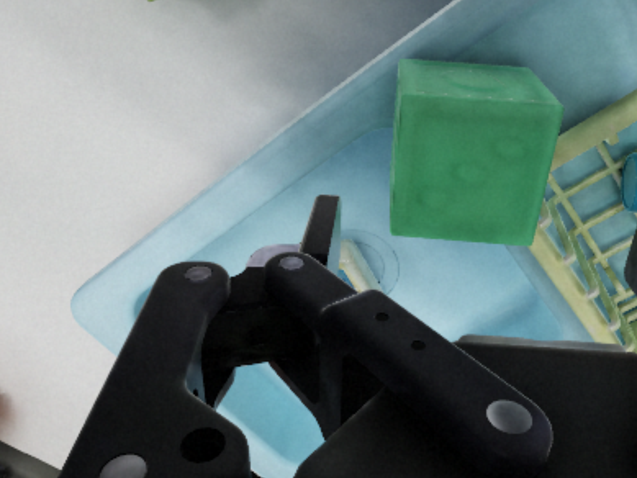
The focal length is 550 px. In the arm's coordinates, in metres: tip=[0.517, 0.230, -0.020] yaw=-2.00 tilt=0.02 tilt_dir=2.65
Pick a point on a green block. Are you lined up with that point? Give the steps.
Green block: at (464, 133)
Where the gripper would land: (467, 177)
Offset right in the image ≈ -0.003 m
Offset up in the image ≈ 0.015 m
Image right, in the arm's axes = (cos(yaw), sin(yaw)) = (cos(-2.00), sin(-2.00)) = (-0.416, -0.909)
Image up, in the arm's axes = (-sin(yaw), cos(yaw)) = (0.909, -0.416)
Move = offset right · image right + offset up · image up = -0.003 · (-0.416, -0.909) + 0.015 · (0.909, -0.416) = (0.015, -0.004) m
Target = tip + move = (0.517, 0.230) + (0.015, -0.004) = (0.532, 0.226) m
Length of the move = √(0.015² + (-0.004)²) = 0.016 m
Lined up (within 0.02 m)? 0.016 < 0.02, so yes
